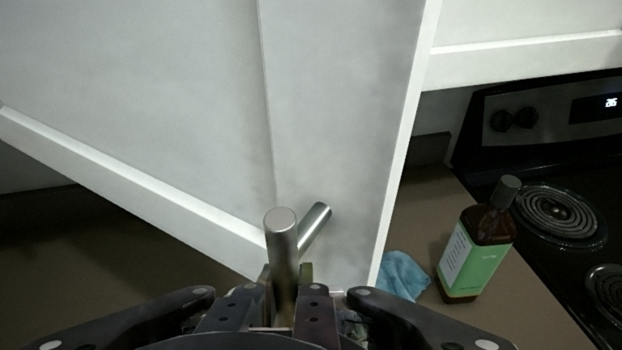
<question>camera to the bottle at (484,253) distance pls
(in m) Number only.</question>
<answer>0.582</answer>
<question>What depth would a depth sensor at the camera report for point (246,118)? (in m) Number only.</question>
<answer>0.160</answer>
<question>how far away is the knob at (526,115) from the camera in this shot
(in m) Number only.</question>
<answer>0.868</answer>
